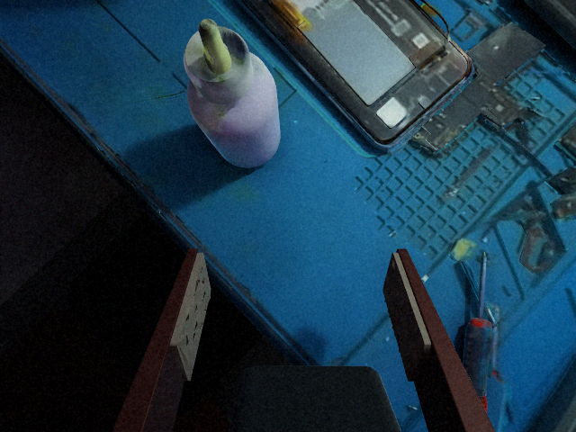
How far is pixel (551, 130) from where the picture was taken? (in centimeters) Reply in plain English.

19.9 cm.

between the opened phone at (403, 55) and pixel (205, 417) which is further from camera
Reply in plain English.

Pixel (205, 417), it's more distant.

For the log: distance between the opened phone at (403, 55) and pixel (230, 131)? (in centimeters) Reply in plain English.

That's roughly 12.0 cm.

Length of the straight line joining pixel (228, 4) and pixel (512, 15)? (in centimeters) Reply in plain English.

Best guess: 17.4 cm.

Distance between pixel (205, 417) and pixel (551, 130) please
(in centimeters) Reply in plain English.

That's roughly 78.0 cm.

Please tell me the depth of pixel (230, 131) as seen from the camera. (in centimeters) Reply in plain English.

Its depth is about 13.5 cm.

